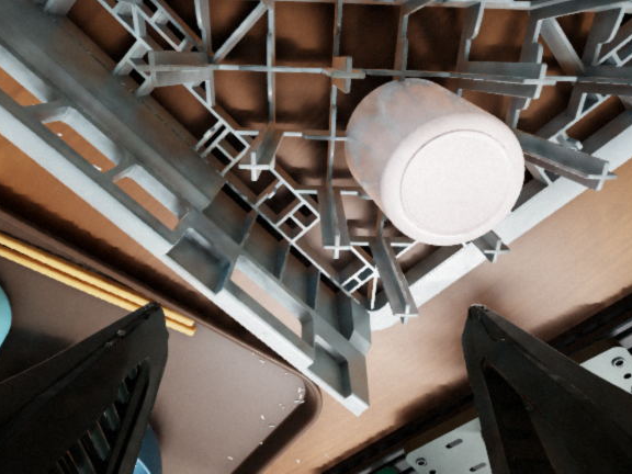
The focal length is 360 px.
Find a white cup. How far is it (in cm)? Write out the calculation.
Position in the image: (405, 148)
Endpoints: (395, 225), (466, 101)
Apparent span = sqrt((466 - 395)**2 + (225 - 101)**2) = 143 px
Real span ~ 5.8 cm
Distance from the camera = focal length * real span / apparent span = 360 * 5.8 / 143 = 14.6 cm
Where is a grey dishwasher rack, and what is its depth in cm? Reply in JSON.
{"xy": [79, 88], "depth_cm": 17.8}
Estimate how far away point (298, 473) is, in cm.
37.4
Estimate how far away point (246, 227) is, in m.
0.229
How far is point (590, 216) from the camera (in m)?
0.266
